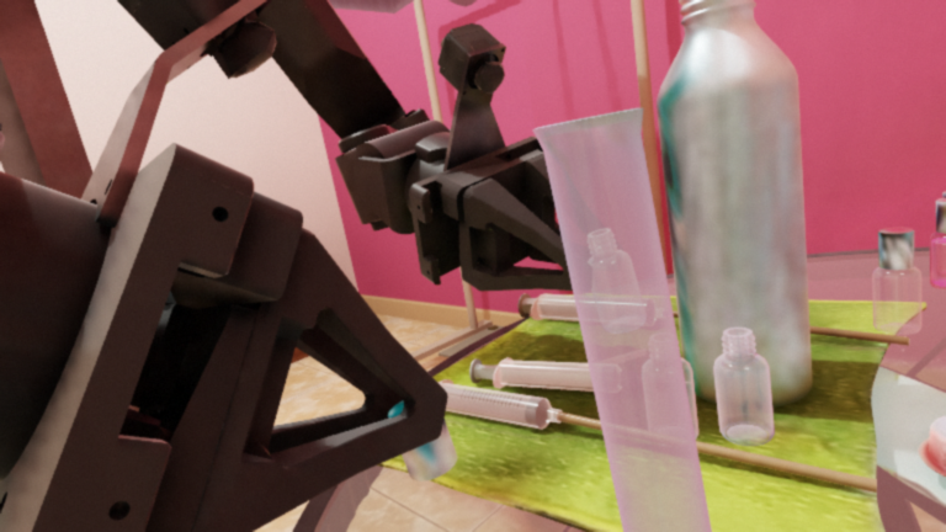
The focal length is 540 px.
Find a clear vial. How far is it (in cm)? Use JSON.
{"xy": [735, 407], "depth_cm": 24.4}
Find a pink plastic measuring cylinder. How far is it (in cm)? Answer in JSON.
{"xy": [617, 339], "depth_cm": 11.8}
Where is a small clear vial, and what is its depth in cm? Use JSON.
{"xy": [896, 304], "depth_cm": 31.7}
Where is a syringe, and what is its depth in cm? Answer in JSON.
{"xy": [529, 377], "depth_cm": 33.8}
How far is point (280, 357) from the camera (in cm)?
12.3
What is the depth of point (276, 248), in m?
0.105
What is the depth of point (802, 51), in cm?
146.6
